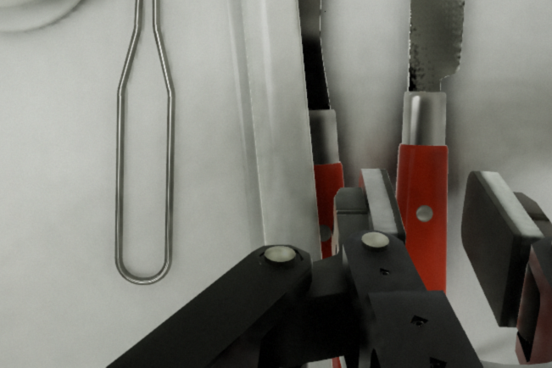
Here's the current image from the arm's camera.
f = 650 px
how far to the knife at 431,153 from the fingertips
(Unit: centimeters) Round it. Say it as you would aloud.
two centimetres
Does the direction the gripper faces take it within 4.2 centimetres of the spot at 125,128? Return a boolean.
false
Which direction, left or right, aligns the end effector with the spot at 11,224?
left
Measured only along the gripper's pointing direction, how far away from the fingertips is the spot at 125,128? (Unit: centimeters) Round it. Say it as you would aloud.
two centimetres
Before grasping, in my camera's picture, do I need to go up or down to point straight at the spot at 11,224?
down
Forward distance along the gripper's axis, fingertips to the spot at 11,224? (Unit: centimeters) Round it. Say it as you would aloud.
one centimetre
